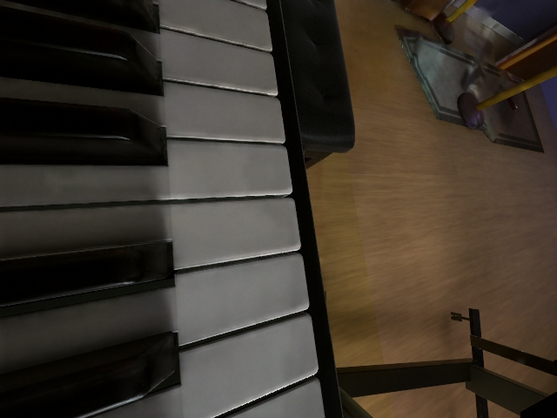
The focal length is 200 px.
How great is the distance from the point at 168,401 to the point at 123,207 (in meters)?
0.061

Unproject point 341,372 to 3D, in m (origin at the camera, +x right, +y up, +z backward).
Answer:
(0.231, -0.597, -0.749)

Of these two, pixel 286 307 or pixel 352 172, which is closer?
pixel 286 307

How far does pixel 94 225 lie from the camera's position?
0.205 feet

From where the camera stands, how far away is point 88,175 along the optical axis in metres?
0.064

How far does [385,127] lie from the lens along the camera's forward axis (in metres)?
1.333

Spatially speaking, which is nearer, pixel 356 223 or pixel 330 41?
pixel 330 41

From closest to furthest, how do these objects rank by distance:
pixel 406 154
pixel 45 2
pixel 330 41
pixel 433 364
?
1. pixel 45 2
2. pixel 330 41
3. pixel 433 364
4. pixel 406 154

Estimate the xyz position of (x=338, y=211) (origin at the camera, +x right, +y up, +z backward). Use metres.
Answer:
(0.313, -0.011, -1.059)

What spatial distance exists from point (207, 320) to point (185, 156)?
0.191 ft

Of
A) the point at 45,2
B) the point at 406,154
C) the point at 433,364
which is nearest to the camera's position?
the point at 45,2

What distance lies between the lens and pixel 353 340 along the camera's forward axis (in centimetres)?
96.1

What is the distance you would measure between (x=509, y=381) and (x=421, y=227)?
0.761m

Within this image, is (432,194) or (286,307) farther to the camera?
(432,194)

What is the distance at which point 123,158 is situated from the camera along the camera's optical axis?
0.070 meters

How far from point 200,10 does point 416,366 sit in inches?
50.32

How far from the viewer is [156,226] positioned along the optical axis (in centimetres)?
6.8

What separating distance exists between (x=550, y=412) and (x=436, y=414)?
1272 millimetres

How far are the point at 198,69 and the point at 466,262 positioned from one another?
196.5cm

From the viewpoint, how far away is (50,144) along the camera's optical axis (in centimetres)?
5.8

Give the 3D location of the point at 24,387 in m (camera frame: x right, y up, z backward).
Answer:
(-0.056, -0.039, -0.045)

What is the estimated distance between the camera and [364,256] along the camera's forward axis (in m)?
1.074

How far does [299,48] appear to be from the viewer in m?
0.463
